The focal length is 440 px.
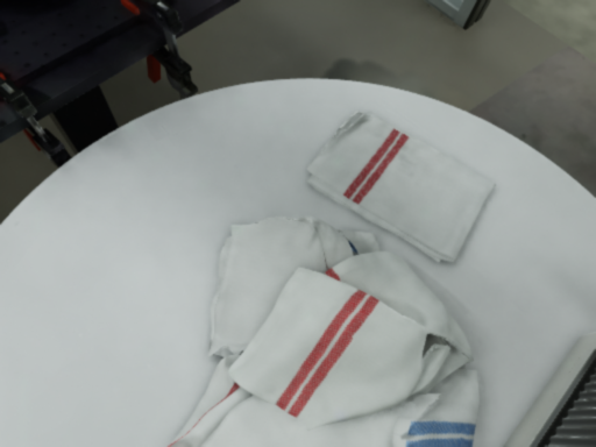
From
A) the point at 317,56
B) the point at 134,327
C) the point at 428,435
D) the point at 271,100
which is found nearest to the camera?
the point at 428,435

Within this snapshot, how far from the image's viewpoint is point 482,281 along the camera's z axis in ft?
1.802

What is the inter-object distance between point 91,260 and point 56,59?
25.8 centimetres

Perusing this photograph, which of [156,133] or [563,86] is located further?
[563,86]

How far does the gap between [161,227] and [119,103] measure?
3.807 feet

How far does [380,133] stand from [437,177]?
0.103 metres

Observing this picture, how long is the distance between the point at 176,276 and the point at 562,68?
1.887m

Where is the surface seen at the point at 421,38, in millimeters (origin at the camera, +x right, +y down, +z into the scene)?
(507, -754, 1780)

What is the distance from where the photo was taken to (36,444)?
1.424ft

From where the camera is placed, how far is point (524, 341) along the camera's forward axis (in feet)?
1.707

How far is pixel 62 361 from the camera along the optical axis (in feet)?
1.537

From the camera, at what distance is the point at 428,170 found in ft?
1.991

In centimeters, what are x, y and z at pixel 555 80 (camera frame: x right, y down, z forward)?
(103.1, -57.0, 174.1)

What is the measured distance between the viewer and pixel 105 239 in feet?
1.744

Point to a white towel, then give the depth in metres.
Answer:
(404, 189), 0.591 metres

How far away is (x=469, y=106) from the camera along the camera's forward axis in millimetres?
1647

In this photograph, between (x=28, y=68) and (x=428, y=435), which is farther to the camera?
(x=28, y=68)

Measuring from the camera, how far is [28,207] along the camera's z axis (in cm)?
54.1
